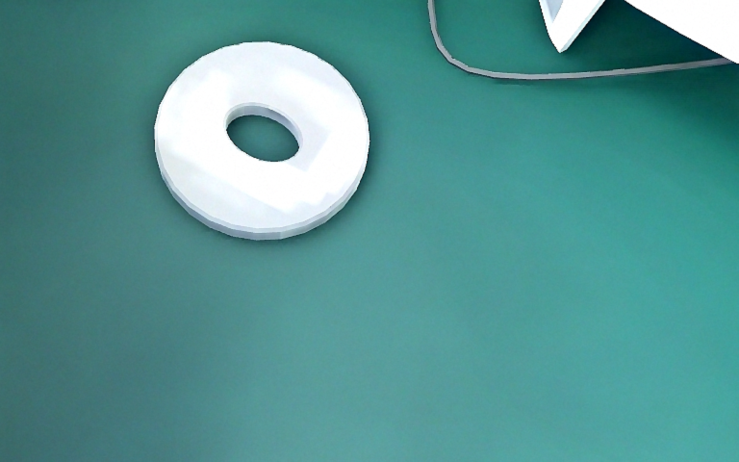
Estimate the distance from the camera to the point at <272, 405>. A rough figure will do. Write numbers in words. twenty-one centimetres
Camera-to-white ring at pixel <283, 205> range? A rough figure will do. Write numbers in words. twenty-two centimetres
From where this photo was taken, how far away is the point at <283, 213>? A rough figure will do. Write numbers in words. twenty-two centimetres
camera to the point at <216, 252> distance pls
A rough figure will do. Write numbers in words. twenty-two centimetres
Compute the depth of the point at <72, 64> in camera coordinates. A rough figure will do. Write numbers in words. twenty-three centimetres
